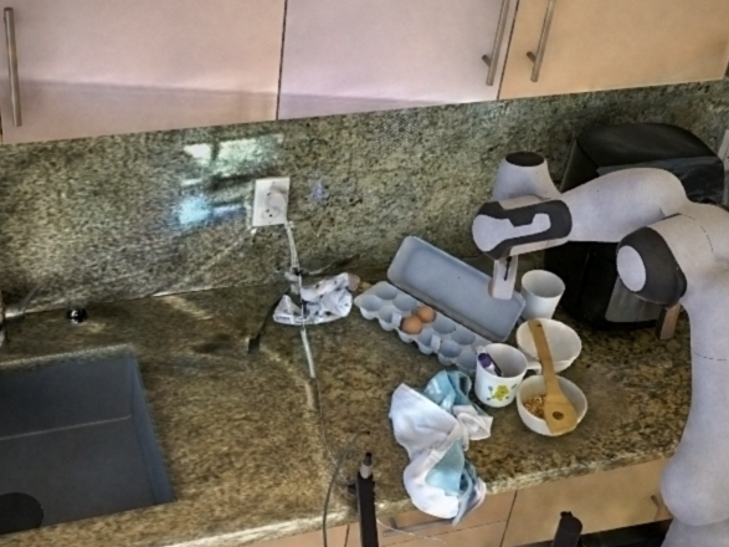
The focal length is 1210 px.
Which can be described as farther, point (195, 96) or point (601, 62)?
point (601, 62)

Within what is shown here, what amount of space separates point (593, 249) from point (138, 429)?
965 mm

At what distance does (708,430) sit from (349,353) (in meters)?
0.83

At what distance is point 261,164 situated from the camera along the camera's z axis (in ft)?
7.54

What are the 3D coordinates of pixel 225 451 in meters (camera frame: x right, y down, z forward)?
(-0.245, 0.314, 2.124)

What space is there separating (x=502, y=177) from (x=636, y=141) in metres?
0.43

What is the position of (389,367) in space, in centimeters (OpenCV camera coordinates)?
(4.8, 18.1, 233.9)

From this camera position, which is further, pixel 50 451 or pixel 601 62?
pixel 50 451

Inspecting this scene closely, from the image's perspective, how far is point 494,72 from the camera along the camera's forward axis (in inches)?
75.30

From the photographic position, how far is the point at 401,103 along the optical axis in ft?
6.36

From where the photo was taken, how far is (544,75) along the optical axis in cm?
200.1

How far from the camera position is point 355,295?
2.49 meters

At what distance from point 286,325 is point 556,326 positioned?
538 mm

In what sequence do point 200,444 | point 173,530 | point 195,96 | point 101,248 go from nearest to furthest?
point 195,96 → point 173,530 → point 200,444 → point 101,248

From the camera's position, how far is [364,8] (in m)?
1.80

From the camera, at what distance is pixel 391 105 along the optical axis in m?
1.93

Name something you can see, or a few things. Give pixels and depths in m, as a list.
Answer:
- egg carton [416,262]: 2.501 m
- white mug [488,392]: 2.257 m

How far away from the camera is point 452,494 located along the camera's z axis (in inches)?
82.17
